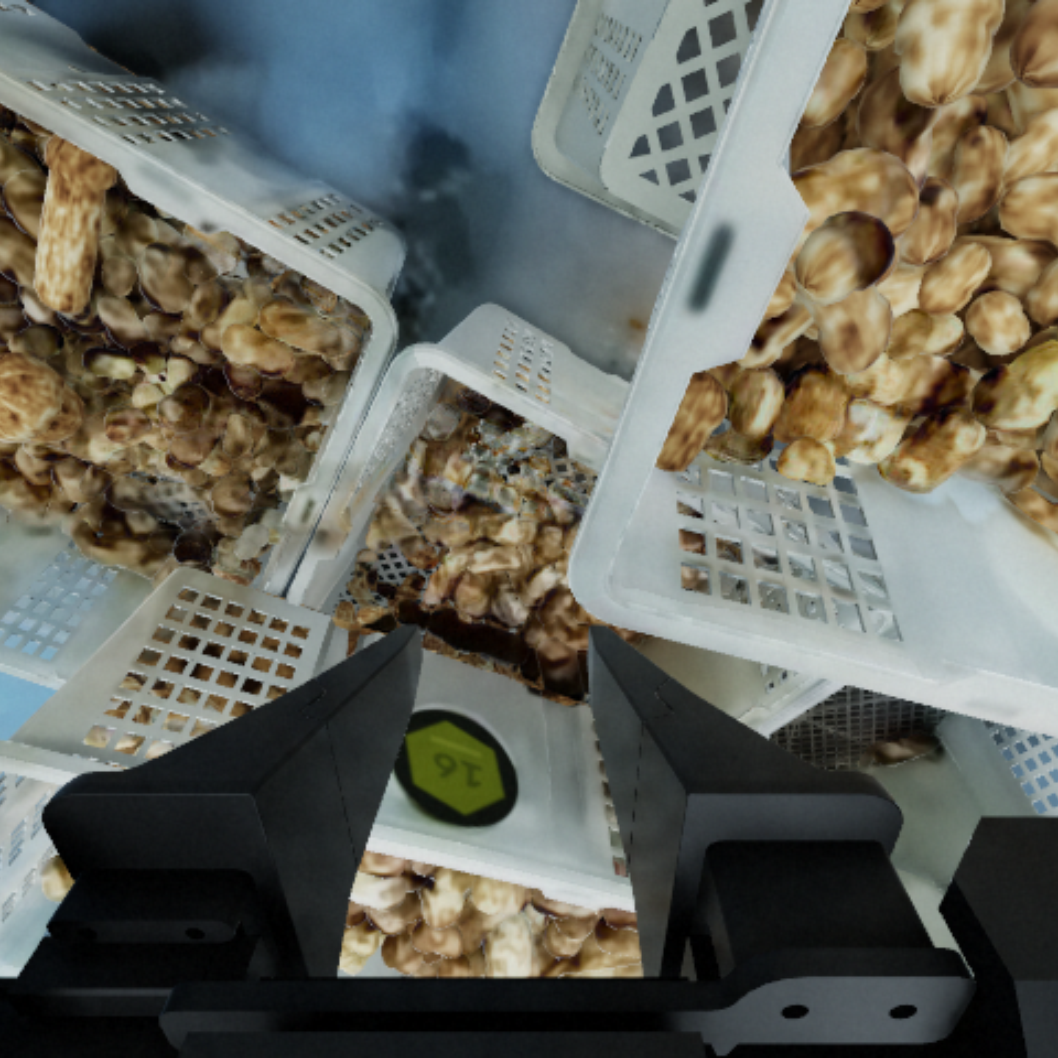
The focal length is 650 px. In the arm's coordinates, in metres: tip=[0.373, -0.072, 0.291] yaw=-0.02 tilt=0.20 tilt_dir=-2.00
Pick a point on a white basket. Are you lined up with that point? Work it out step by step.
White basket: at (569, 131)
Going straight down, the gripper lands at: (573, 228)
Gap right in the image ~ -0.001 m
Gap up in the image ~ 0.066 m
Image right, in the arm's axes = (cos(yaw), sin(yaw)) = (cos(-0.02), sin(-0.02)) = (1.000, -0.020)
Image up, in the arm's axes = (-sin(yaw), cos(yaw)) = (0.020, 1.000)
Move = gap right * image right + gap up * image up = -0.001 * (1.000, -0.020) + 0.066 * (0.020, 1.000) = (0.000, 0.066) m
Goal = tip + move = (0.373, -0.072) + (0.000, 0.066) = (0.373, -0.006) m
Length of the move = sqrt(0.000**2 + 0.066**2) = 0.066 m
Lined up (within 0.02 m)? 0.066 >= 0.02, so no
